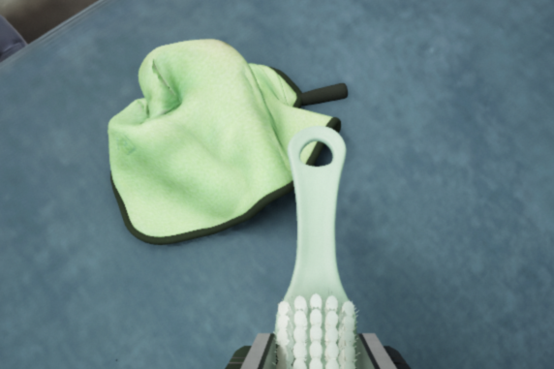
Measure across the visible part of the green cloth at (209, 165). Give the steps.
True size ≈ 15.8 cm
Endpoints: (184, 241), (246, 62)
Size in pixels = √((246 − 184)² + (241 − 62)²) = 189 px
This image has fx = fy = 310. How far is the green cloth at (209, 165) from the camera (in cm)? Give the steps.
Distance from the camera = focal length × true size ÷ size in pixels = 310 × 15.8 ÷ 189 = 25.9 cm
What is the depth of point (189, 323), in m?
0.26
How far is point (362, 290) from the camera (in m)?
0.26
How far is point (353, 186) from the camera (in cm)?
28.7
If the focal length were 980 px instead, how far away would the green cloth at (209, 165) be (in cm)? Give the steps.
Distance from the camera = focal length × true size ÷ size in pixels = 980 × 15.8 ÷ 189 = 81.9 cm
